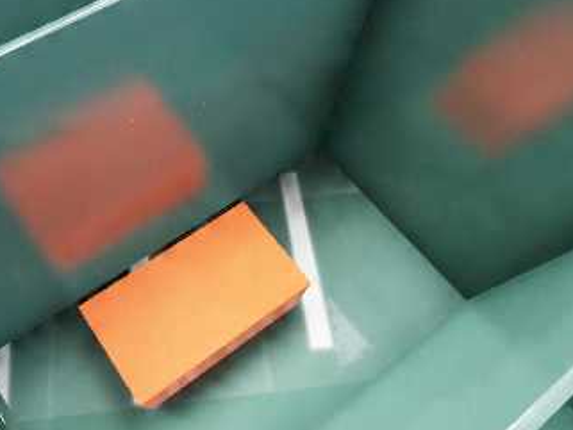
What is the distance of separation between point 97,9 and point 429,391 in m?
0.063

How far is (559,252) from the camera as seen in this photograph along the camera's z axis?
0.084m

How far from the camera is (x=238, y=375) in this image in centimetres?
9.1

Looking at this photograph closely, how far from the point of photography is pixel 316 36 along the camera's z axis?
83mm

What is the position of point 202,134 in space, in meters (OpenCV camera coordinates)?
(-0.017, -0.015, 0.079)

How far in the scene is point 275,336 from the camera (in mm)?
97

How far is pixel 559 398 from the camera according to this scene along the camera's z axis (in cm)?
3.4

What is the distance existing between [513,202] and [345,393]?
0.172 ft

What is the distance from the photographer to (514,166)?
82 millimetres

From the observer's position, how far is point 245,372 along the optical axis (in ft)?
0.300

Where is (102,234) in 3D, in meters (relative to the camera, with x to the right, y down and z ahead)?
(-0.039, 0.004, 0.079)

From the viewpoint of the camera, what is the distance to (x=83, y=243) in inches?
3.00

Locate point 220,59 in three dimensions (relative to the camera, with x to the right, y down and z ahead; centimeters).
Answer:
(-1.2, -2.4, 6.8)

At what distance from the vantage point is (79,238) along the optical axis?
7.4 cm
